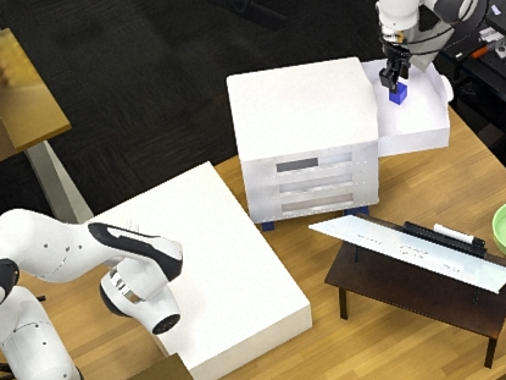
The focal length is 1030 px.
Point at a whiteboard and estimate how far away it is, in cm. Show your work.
Location: (370, 232)
Opposite edges: (324, 221), (504, 284)
Size in the image = √((504 - 324)² + (284 - 221)²) = 191 px
Actual size ≈ 40.8 cm
Distance from the camera = focal length · actual size / size in the image = 1030 · 40.8 / 191 = 220.0 cm
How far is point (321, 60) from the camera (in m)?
3.88
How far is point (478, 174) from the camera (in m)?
2.68
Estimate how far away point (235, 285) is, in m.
2.39
